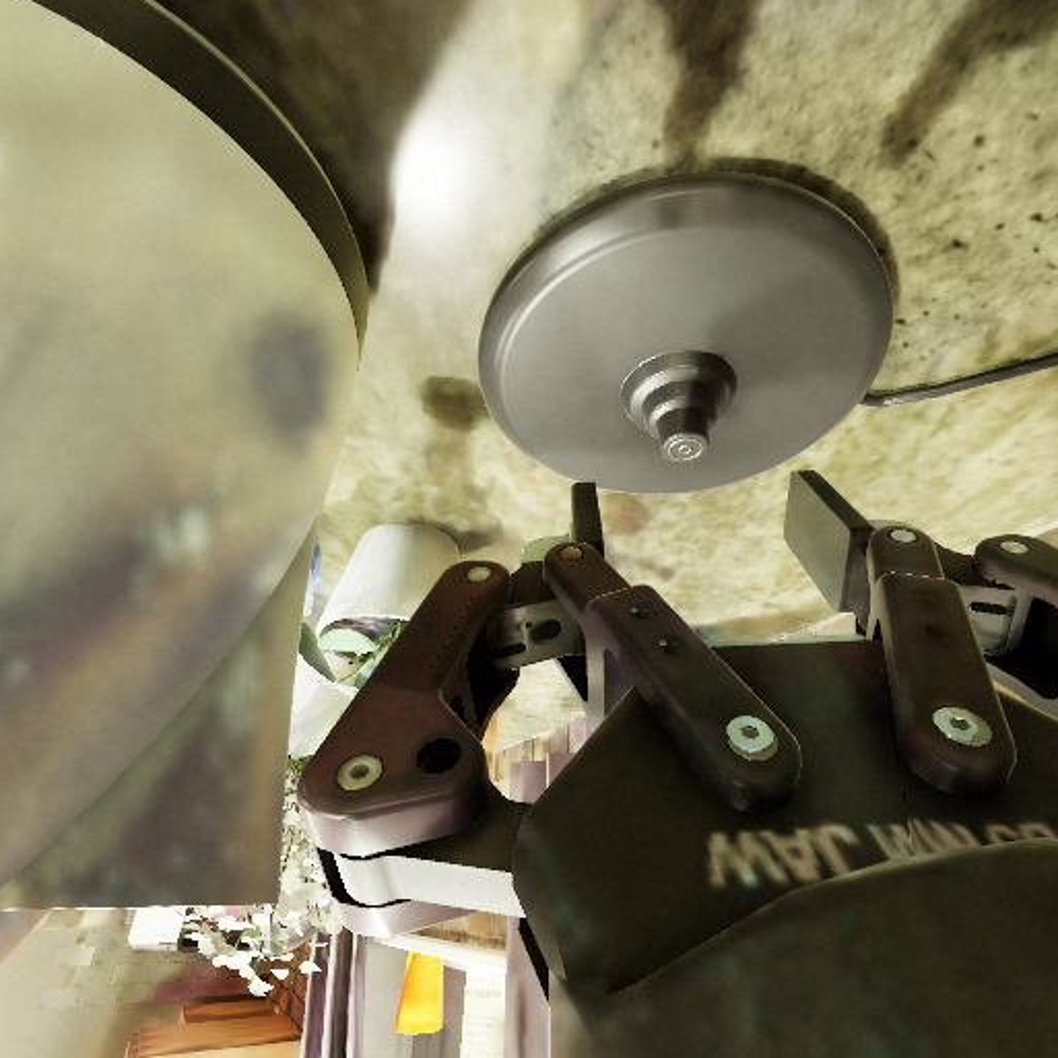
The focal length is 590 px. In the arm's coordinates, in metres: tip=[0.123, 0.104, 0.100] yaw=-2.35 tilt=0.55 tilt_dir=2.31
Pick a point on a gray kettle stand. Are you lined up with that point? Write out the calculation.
Gray kettle stand: pixel (650, 386)
Going straight down, the gripper lands at: (666, 327)
Gap right in the picture ≈ -0.004 m
Gap up in the picture ≈ -0.023 m
Picture right, in the arm's axes = (cos(yaw), sin(yaw)) = (cos(-2.35), sin(-2.35)) = (-0.703, -0.711)
Picture up, in the arm's axes = (-sin(yaw), cos(yaw)) = (0.711, -0.703)
Move = gap right × picture right + gap up × picture up = -0.004 × (-0.703, -0.711) + (-0.023) × (0.711, -0.703) = (-0.014, 0.019) m
Goal = tip + move = (0.123, 0.104) + (-0.014, 0.019) = (0.109, 0.123) m
Length of the move = √((-0.014)² + 0.019²) = 0.024 m
Lined up (within 0.02 m)? 0.024 ≥ 0.02, so no
